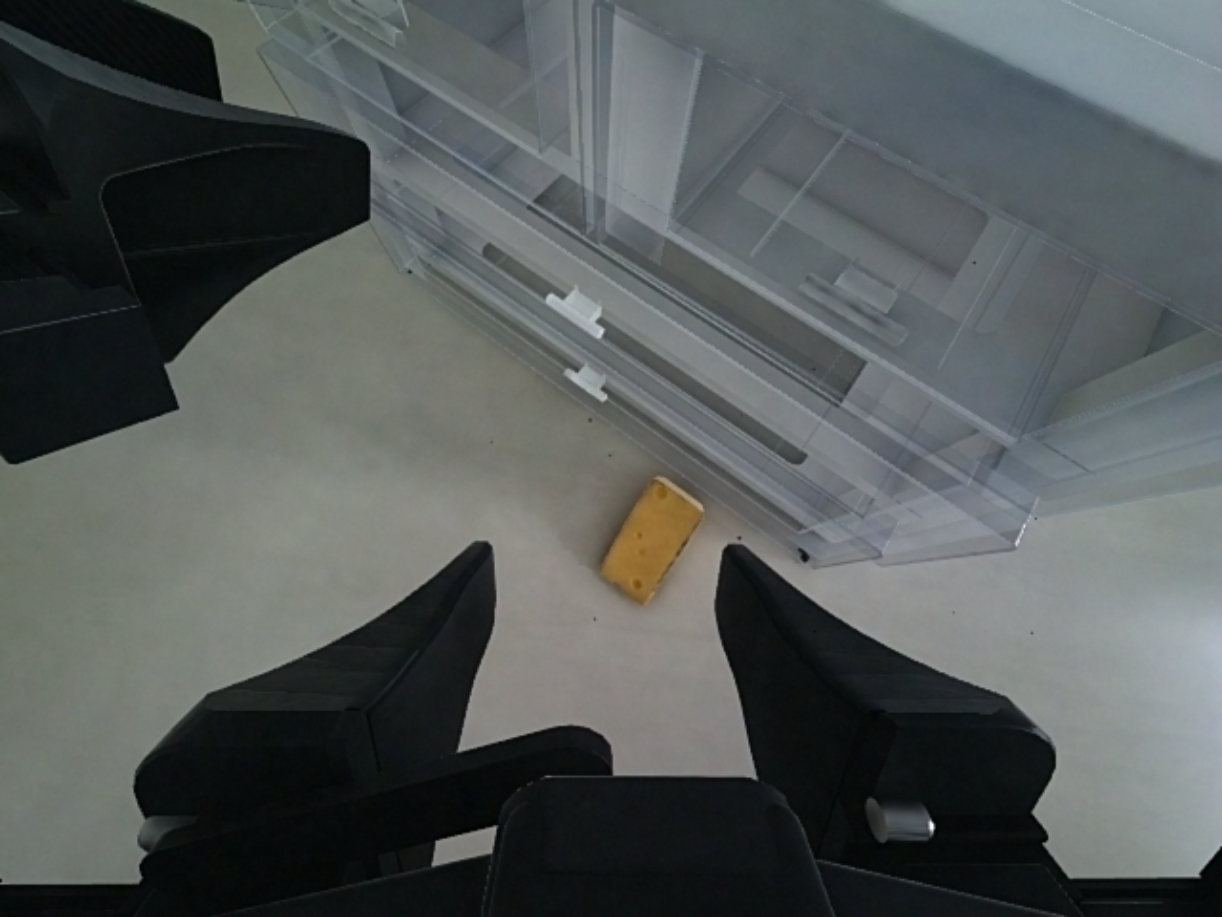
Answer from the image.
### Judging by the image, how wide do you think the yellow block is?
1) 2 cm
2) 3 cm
2

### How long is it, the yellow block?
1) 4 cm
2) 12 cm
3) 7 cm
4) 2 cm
3

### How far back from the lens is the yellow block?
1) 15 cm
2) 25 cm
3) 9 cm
2

